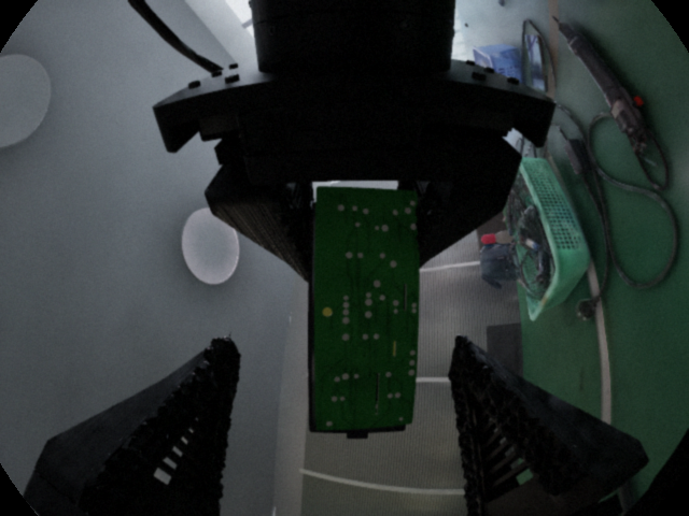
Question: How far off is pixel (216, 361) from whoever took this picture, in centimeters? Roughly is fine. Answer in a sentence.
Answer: The z-distance from the camera to pixel (216, 361) is 8 centimeters.

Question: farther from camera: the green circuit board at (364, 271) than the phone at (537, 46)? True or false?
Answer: false

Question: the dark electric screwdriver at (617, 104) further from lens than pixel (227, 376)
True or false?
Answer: true

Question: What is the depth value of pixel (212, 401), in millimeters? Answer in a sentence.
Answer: Pixel (212, 401) sits 81 millimeters from the camera.

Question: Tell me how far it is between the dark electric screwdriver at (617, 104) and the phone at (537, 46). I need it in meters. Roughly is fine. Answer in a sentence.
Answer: The segment joining the dark electric screwdriver at (617, 104) and the phone at (537, 46) has a length of 0.34 meters.

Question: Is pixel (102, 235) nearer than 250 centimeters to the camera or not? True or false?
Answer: true

